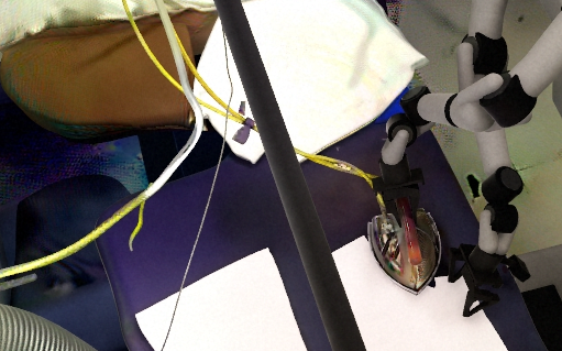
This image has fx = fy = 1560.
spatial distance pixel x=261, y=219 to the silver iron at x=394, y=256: 0.33 m
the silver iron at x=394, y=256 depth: 3.13 m
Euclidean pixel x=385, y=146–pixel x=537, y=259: 0.93 m
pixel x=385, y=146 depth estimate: 3.07 m
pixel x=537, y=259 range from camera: 3.85 m
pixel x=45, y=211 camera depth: 4.04 m
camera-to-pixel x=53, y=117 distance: 3.50 m
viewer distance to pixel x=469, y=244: 3.06 m
